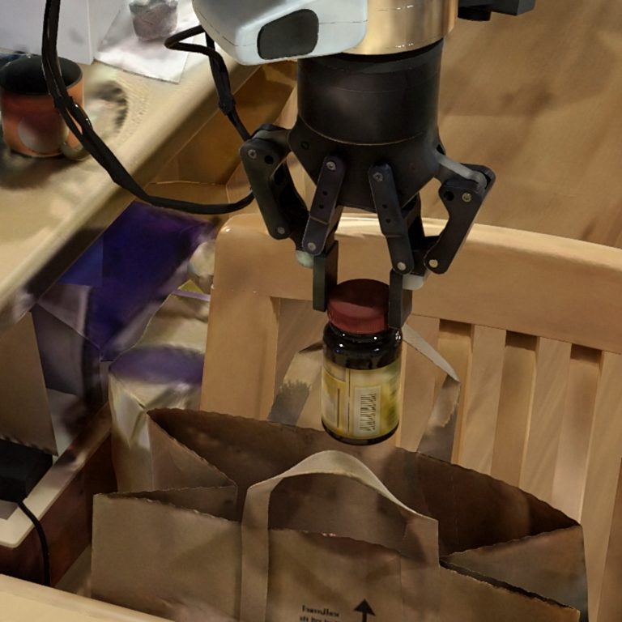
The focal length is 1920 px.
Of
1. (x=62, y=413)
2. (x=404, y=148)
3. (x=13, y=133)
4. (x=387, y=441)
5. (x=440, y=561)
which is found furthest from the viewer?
(x=62, y=413)

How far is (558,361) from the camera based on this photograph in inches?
105.15

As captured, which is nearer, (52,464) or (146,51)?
(52,464)

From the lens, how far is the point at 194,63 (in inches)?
95.93

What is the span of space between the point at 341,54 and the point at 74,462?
54.25 inches

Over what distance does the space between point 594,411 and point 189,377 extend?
0.923 meters

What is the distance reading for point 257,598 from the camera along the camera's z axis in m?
1.127

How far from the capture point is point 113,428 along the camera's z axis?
7.341ft

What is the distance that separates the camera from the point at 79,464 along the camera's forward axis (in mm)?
2264

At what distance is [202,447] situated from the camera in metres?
1.231

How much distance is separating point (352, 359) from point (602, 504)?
1398 millimetres

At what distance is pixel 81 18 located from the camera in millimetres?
2401

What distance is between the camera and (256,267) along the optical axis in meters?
1.320

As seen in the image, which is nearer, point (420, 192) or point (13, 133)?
point (13, 133)

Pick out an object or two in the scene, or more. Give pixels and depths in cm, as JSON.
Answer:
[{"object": "dark red bottle cap", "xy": [367, 306], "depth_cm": 107.0}]

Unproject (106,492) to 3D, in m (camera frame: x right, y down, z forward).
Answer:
(-0.252, 0.224, 2.360)

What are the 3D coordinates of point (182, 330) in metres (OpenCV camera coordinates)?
(-0.152, 0.023, 2.268)

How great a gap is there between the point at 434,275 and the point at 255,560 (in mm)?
271
